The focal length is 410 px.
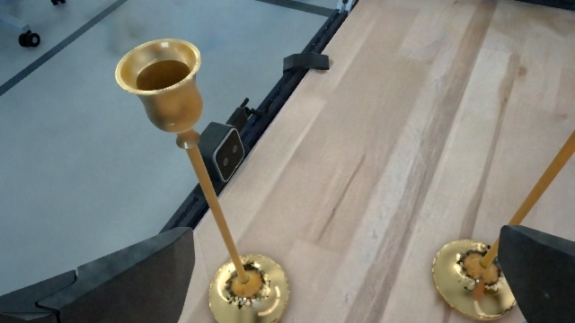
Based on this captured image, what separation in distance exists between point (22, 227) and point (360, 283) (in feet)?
4.700

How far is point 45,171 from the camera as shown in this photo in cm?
154.4

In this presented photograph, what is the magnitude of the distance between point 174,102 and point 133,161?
58.66 inches

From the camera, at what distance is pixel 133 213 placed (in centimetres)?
140.3

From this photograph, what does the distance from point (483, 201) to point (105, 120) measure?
1618 mm

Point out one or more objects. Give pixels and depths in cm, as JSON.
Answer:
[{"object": "gold candle stick holder", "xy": [260, 285], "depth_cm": 33.4}]

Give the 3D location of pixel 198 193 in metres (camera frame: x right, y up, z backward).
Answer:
(-0.089, -0.032, -0.410)

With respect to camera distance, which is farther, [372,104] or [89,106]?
[89,106]

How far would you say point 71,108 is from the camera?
1753 mm

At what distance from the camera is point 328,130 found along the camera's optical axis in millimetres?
454

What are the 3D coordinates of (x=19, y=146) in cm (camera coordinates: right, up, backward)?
(-106.5, 5.9, -163.4)

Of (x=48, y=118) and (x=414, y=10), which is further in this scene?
(x=48, y=118)

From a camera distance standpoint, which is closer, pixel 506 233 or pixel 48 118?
pixel 506 233

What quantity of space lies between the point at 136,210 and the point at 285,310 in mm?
1192

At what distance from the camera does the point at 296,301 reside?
0.340 metres

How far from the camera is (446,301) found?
326 mm

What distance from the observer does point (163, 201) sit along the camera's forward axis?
1.425 meters

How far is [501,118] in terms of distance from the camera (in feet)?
1.463
